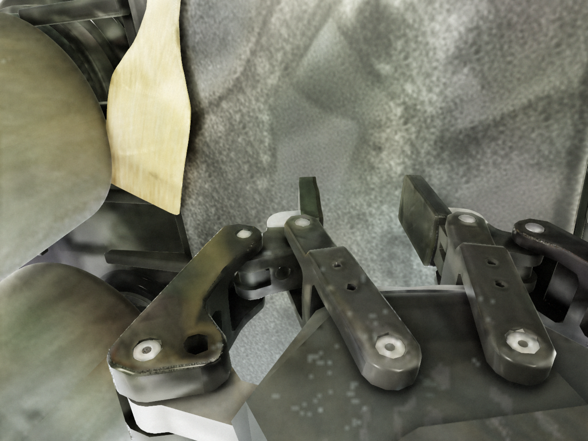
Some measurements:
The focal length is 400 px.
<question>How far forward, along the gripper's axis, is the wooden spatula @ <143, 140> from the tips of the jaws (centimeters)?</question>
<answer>~9.3 centimetres</answer>
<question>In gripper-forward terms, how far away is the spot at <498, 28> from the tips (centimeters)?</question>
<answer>~2.9 centimetres</answer>
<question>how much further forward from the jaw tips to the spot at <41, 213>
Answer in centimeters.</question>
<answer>~4.6 centimetres</answer>
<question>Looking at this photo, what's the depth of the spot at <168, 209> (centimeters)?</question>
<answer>~27.3 centimetres</answer>
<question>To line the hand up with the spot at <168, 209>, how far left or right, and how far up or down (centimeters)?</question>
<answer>10.8 centimetres to the left / 5.0 centimetres down</answer>
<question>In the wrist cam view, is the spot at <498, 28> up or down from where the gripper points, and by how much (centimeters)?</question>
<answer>6.4 centimetres up</answer>
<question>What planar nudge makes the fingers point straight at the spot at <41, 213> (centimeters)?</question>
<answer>16.5 centimetres to the left / 2.9 centimetres down</answer>
